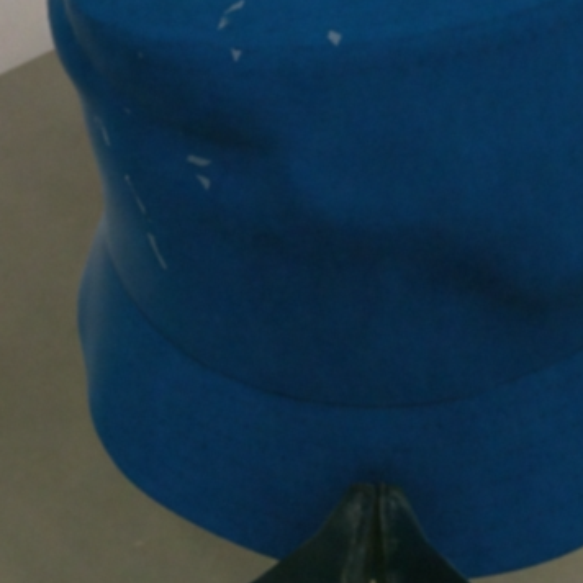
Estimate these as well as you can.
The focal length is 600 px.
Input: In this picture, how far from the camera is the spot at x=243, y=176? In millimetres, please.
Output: 111 millimetres
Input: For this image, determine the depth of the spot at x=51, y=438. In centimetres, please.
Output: 35.5 centimetres
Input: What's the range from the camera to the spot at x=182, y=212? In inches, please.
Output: 4.9 inches
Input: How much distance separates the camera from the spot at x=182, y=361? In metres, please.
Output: 0.154 metres
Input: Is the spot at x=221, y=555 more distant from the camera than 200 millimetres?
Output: yep
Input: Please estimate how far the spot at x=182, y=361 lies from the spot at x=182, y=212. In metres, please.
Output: 0.044 metres
